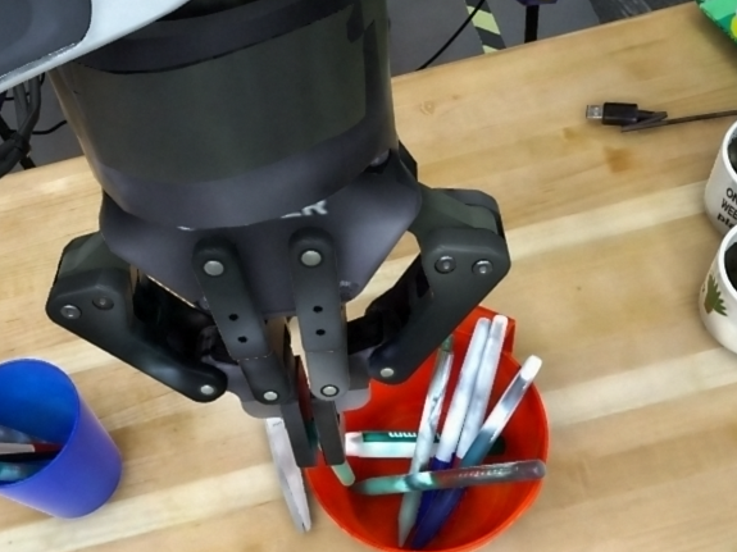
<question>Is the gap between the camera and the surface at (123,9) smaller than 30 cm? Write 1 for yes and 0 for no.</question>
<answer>1</answer>
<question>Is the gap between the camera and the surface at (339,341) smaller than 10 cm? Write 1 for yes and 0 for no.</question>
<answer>0</answer>
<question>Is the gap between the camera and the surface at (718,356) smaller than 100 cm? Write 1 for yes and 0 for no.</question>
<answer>1</answer>
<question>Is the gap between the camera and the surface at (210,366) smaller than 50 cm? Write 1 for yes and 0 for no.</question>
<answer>1</answer>
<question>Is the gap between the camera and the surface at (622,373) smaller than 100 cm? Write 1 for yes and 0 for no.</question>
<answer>1</answer>
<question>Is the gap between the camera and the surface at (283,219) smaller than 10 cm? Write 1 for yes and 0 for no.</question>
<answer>0</answer>
